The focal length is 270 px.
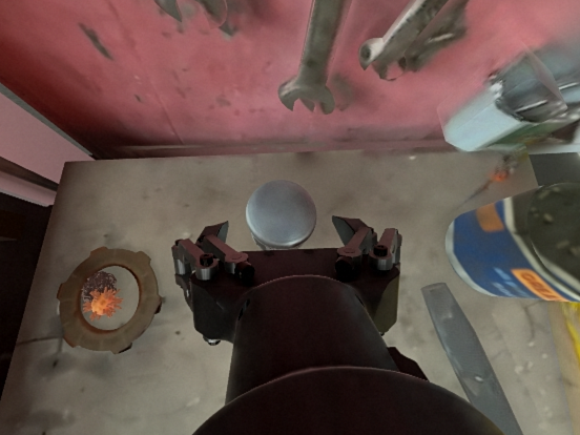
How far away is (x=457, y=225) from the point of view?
28.7cm

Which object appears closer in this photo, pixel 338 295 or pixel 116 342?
pixel 338 295

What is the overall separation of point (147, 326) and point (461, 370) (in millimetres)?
275

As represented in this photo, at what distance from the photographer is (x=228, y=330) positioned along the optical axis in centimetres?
10.8

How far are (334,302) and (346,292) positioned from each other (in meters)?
0.012

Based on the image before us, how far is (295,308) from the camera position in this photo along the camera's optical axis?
0.079 metres

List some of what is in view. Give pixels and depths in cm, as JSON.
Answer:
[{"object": "clutch friction plate", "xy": [96, 263], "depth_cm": 26.1}, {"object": "blue grease can", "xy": [526, 245], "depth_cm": 20.7}, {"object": "spiky scrubber", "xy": [102, 306], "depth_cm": 23.9}]

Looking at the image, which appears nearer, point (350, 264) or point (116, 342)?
point (350, 264)

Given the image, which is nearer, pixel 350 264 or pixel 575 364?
pixel 350 264

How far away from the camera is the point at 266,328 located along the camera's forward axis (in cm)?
7.6

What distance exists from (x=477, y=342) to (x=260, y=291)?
0.240 meters

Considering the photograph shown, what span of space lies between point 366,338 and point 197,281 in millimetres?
73

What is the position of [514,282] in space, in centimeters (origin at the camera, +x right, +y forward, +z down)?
(17.1, 23.4, 4.8)

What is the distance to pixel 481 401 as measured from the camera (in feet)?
0.808

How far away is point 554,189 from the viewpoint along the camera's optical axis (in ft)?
0.767

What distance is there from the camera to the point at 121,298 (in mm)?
252

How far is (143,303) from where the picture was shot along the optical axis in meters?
0.258

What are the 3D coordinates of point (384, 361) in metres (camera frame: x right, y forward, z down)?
(0.021, 0.068, 0.033)
